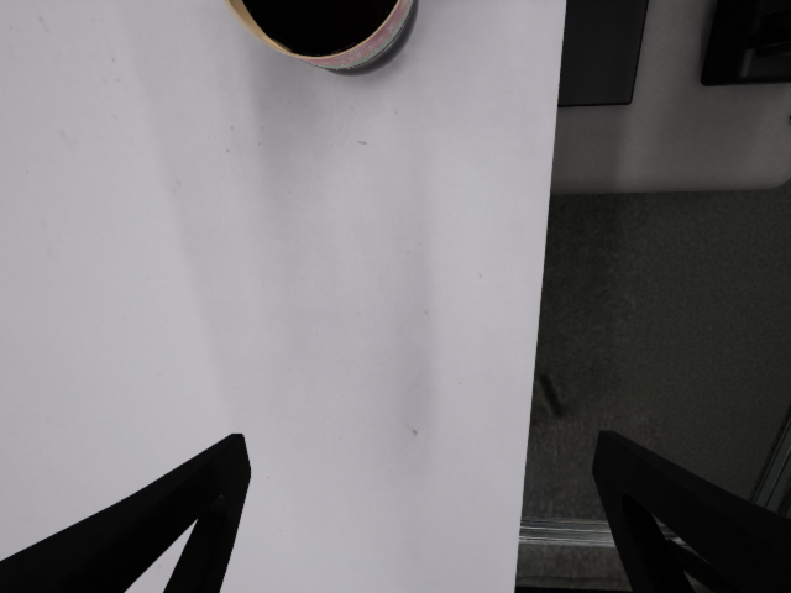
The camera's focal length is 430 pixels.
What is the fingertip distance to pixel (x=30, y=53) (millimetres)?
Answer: That's about 291 millimetres.
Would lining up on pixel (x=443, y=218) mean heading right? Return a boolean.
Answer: true
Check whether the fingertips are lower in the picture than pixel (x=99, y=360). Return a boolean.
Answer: True.
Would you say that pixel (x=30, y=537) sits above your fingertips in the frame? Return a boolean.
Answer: False.
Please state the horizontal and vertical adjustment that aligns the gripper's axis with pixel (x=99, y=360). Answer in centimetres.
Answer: It's 22.3 centimetres left and 8.3 centimetres down.
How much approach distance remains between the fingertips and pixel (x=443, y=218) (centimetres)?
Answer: Pixel (x=443, y=218): 16.5 centimetres.
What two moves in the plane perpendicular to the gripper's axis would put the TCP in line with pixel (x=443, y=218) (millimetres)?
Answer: Shift 19 millimetres right and 24 millimetres up.
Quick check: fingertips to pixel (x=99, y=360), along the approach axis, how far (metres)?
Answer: 0.175 metres.
